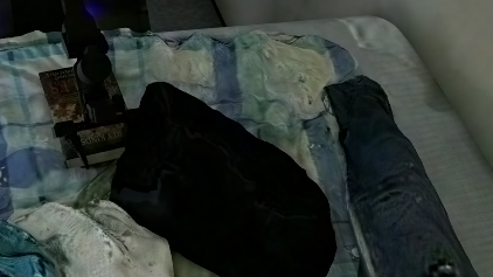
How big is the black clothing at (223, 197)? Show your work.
Actual span ~ 48.0 cm
Opposite edges: (129, 134), (329, 270)
Span in the image = sqrt((329 - 129)**2 + (270 - 134)**2) = 242 px
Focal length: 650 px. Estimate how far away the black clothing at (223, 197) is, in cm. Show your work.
Depth = focal length * actual span / span in the image = 650 * 48.0 / 242 = 128.9 cm
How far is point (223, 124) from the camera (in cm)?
134.2
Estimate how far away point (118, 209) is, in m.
1.23
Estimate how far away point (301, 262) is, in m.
1.25
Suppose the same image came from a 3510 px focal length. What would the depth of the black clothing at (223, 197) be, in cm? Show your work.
Depth = focal length * actual span / span in the image = 3510 * 48.0 / 242 = 696.2 cm
